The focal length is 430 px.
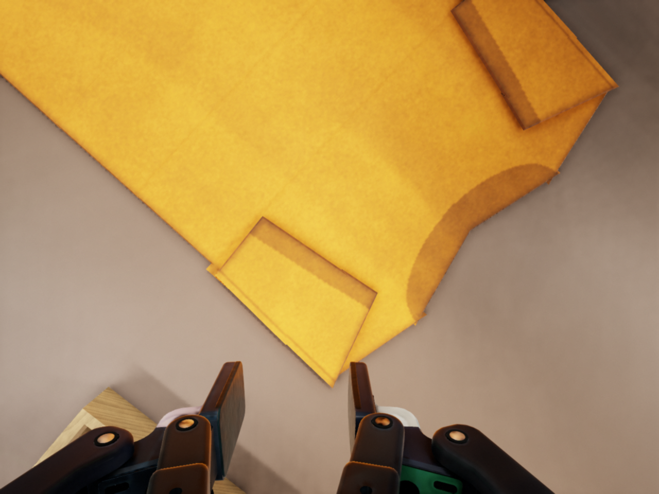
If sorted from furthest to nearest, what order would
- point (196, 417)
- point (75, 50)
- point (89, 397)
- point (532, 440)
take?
point (532, 440) > point (89, 397) > point (75, 50) > point (196, 417)

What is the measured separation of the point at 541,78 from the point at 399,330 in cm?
22.1

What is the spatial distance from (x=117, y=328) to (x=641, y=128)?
1.452ft

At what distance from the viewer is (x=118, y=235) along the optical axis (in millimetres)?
327

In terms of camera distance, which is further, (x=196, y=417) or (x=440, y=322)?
(x=440, y=322)

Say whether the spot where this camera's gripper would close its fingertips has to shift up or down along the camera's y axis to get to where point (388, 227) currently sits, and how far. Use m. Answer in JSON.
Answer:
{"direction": "up", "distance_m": 0.067}

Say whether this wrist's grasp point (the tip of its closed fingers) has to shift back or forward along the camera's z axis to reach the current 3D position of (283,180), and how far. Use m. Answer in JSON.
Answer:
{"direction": "forward", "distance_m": 0.164}

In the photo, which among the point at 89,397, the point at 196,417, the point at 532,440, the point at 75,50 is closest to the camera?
the point at 196,417

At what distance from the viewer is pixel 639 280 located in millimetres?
352

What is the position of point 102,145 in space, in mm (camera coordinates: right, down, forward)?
(-168, -75, 318)

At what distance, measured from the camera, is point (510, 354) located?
0.350 m

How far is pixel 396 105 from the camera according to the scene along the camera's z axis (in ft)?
1.074

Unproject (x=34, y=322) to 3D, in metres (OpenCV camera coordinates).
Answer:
(-0.225, 0.058, 0.328)

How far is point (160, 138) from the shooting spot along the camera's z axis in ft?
1.049

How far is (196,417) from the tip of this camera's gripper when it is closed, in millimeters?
51

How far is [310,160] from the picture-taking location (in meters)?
0.327

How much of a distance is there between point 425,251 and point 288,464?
203 mm

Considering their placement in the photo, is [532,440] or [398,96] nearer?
[398,96]

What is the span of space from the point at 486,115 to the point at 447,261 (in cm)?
11.7

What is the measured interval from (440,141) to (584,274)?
160 millimetres

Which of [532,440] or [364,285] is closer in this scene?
[364,285]

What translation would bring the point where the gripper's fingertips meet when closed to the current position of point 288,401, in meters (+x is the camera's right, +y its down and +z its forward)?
(-0.020, 0.071, 0.180)

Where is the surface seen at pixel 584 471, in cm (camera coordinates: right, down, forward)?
(21.3, 18.7, 35.9)

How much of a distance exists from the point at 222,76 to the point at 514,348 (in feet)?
1.024

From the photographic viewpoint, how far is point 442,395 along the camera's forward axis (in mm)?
349

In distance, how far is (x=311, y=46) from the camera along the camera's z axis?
0.321 meters

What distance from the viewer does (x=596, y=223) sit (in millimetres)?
347
